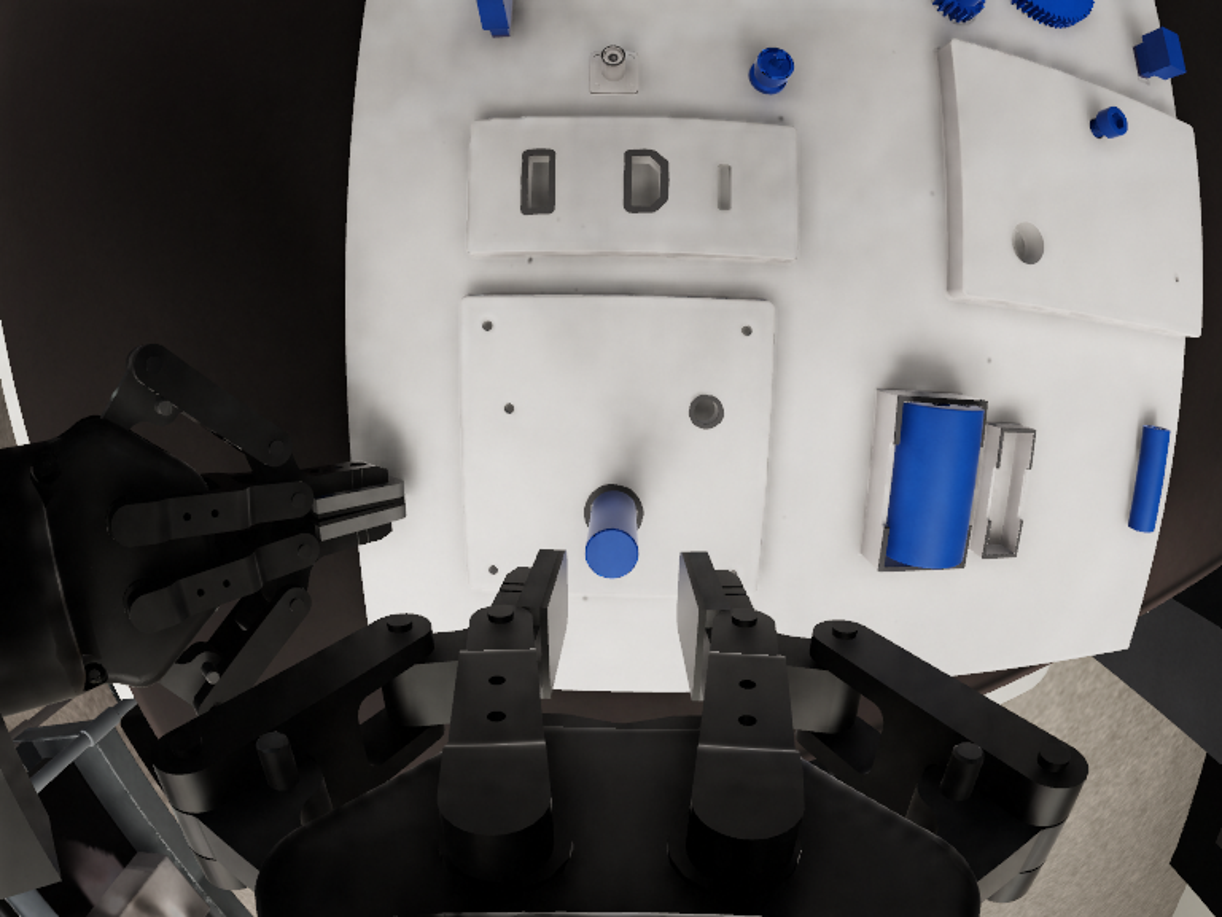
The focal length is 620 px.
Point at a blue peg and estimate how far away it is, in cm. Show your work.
Position in the image: (618, 540)
Edges: (587, 534), (638, 534)
Size in the image = 638 - 587 = 51 px
Physical size ~ 1.5 cm
Depth = focal length * physical size / size in the image = 620 * 1.5 / 51 = 18.2 cm
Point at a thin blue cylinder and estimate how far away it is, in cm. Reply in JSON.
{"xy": [1144, 476], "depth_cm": 21.6}
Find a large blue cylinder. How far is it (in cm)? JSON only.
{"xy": [942, 430], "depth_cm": 19.2}
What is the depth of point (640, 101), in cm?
20.1
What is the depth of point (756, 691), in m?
0.08
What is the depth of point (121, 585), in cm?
14.0
